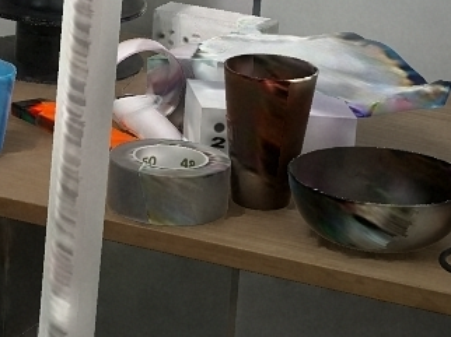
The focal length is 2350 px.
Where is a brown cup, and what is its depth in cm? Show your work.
Location: (273, 94)
Edge pixels: (241, 206), (274, 54)
Apparent size = sqrt((274 - 241)**2 + (206 - 54)**2) = 156 px
True size ~ 15.1 cm
Depth = focal length * true size / apparent size = 2350 * 15.1 / 156 = 227.5 cm
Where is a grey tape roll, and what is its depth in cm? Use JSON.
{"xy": [147, 169], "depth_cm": 216.2}
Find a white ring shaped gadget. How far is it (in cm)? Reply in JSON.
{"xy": [153, 109], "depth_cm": 235.9}
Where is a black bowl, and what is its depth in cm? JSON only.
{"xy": [338, 181], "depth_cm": 222.8}
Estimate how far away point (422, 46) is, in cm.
269.7
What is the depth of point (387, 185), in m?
2.232
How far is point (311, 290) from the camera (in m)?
2.821
